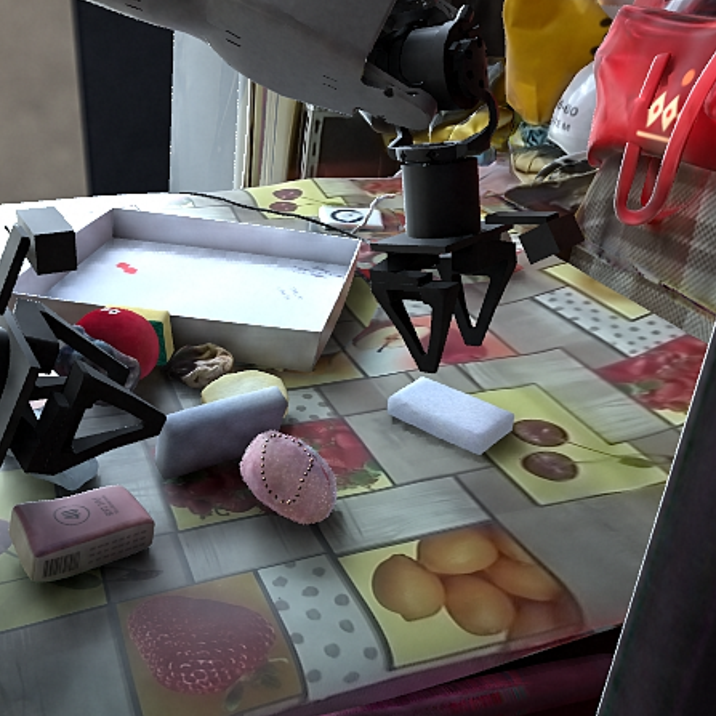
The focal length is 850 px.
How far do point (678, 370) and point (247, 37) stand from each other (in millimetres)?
467

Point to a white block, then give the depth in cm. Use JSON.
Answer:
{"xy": [180, 439], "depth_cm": 57.2}

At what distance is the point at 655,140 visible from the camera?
3.395 feet

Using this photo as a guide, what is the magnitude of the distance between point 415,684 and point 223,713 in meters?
0.100

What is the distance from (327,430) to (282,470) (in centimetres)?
14.0

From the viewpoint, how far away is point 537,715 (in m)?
0.486

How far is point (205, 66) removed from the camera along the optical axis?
2257 millimetres

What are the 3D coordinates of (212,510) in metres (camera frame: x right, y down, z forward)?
(-0.098, 0.102, 0.574)

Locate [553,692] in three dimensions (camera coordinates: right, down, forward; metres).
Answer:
(0.106, 0.181, 0.468)

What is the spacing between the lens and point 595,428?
70.1 centimetres

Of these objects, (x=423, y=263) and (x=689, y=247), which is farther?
(x=689, y=247)

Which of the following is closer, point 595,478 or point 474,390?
point 595,478

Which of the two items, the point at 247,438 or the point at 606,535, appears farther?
the point at 247,438

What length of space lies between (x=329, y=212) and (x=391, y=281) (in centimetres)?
50.7

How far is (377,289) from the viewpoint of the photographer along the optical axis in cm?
63.1

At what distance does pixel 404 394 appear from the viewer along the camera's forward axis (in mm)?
696

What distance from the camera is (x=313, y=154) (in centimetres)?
179.9

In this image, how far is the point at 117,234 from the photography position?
0.997m

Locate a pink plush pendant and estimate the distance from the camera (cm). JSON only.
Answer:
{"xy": [298, 497], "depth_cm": 53.9}
